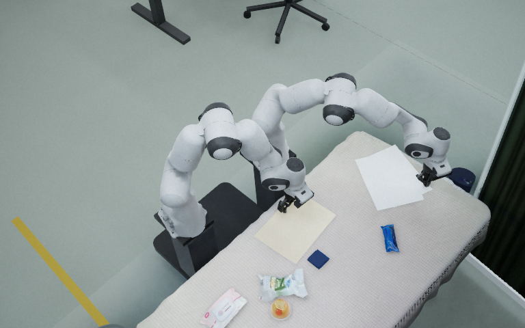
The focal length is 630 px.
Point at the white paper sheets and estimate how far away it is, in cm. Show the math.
Pixel: (392, 177)
Opposite edges: (367, 188), (415, 168)
Size in the image = sqrt((415 - 367)^2 + (188 - 168)^2) = 52 px
Physical size: about 24.4 cm
Depth = focal length * physical size / size in the image = 630 * 24.4 / 52 = 295.6 cm
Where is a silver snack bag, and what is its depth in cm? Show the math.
Pixel: (286, 283)
Opposite edges: (260, 287), (304, 282)
Size in the image = sqrt((304 - 260)^2 + (287 - 282)^2) = 44 px
Physical size: about 17.4 cm
Depth = focal length * physical size / size in the image = 630 * 17.4 / 44 = 249.1 cm
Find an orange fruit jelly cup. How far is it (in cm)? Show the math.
Pixel: (284, 308)
Opposite edges: (272, 302), (288, 317)
Size in the image = sqrt((288 - 272)^2 + (317 - 302)^2) = 22 px
Physical size: about 8.7 cm
Depth = focal length * physical size / size in the image = 630 * 8.7 / 22 = 249.1 cm
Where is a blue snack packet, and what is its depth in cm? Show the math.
Pixel: (391, 237)
Opposite edges: (386, 225), (392, 250)
Size in the image = sqrt((392 - 386)^2 + (250 - 225)^2) = 26 px
Physical size: about 11.2 cm
Depth = focal length * physical size / size in the image = 630 * 11.2 / 26 = 271.4 cm
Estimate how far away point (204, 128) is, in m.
2.196
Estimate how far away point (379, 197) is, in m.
2.741
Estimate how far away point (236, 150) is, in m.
2.175
